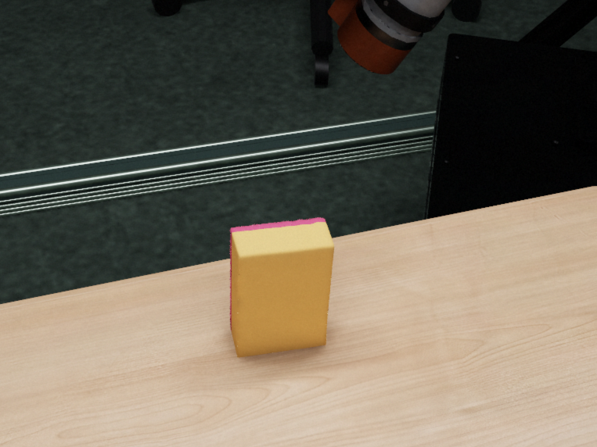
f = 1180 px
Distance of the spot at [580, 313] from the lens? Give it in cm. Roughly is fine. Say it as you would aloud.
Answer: Ninety-three centimetres.
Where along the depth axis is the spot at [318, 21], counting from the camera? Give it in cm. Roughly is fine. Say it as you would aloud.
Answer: Two hundred fourteen centimetres.
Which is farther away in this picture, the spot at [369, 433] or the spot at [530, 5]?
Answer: The spot at [530, 5].
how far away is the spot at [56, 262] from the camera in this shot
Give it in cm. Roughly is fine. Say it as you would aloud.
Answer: One hundred eighty-three centimetres.
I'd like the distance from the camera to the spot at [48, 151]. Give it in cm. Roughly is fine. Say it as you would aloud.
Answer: Two hundred one centimetres.
